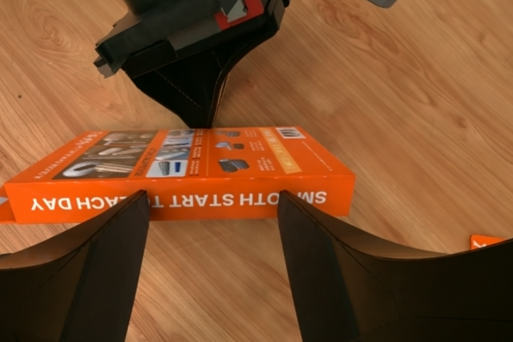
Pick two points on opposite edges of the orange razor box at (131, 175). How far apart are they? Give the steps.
Real size ≈ 17.0 cm
Endpoints: (10, 178), (350, 170)
Size in the image = √((350 - 10)² + (178 - 170)²) = 340 px
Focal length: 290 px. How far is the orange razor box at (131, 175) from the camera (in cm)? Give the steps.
Depth = focal length × real size / size in the image = 290 × 17.0 / 340 = 14.5 cm
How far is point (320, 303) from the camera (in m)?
0.095
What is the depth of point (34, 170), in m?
0.156
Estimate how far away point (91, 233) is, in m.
0.089
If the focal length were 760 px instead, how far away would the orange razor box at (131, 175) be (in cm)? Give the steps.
Depth = focal length × real size / size in the image = 760 × 17.0 / 340 = 38.0 cm
